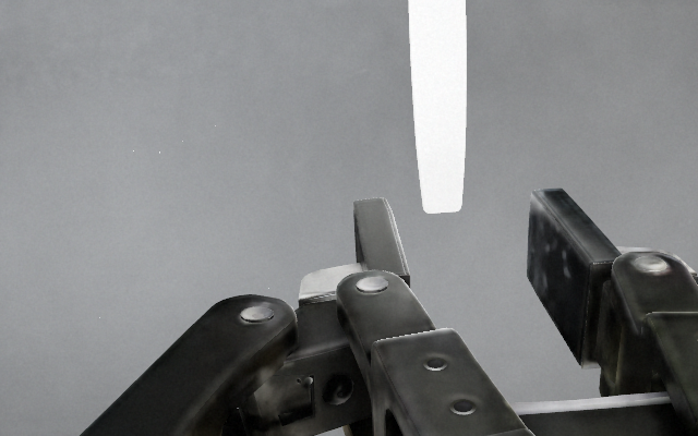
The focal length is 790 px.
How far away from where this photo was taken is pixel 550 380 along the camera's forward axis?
0.347 metres

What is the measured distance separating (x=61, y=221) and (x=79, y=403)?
7.9cm

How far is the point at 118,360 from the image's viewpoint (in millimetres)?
332

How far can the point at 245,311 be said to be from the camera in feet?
0.392

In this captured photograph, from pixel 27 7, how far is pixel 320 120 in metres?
0.118

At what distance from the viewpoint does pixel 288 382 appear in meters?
0.119

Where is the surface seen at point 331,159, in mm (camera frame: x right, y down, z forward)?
(-7, -24, 319)

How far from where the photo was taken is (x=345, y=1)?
30.6cm

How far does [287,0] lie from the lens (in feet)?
1.000

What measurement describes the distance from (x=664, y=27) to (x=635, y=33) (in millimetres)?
12

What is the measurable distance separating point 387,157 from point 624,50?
0.104 meters

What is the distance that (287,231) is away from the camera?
12.79 inches

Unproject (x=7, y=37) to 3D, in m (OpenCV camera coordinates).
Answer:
(-0.130, -0.069, 0.301)

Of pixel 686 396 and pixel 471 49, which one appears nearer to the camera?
pixel 686 396

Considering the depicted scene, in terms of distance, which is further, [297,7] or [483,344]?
[483,344]

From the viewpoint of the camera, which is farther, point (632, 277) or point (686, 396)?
point (632, 277)

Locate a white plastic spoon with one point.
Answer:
(436, 51)

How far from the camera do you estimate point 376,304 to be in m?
0.119
